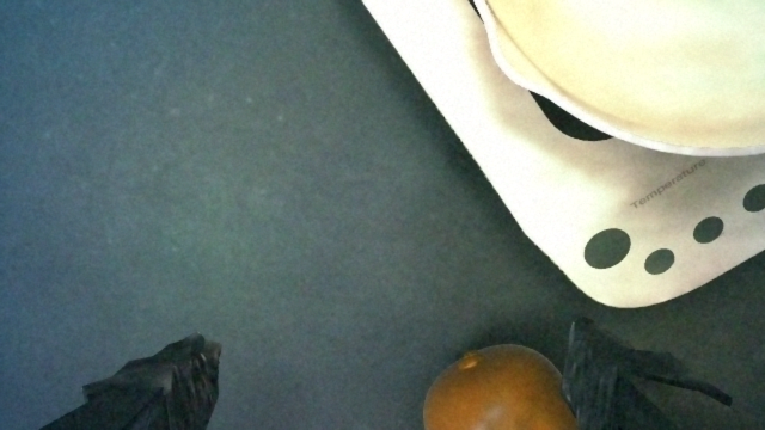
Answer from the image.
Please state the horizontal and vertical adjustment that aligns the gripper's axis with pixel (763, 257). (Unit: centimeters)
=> right: 11.1 centimeters and down: 1.1 centimeters
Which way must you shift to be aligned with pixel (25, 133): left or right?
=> left
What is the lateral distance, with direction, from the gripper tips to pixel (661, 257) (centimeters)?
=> right: 7.2 centimeters
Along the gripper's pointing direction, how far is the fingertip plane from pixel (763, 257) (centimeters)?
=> 8.4 centimeters
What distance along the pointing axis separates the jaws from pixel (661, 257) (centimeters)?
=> 5.8 centimeters
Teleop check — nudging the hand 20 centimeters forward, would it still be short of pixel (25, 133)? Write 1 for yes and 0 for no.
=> 0
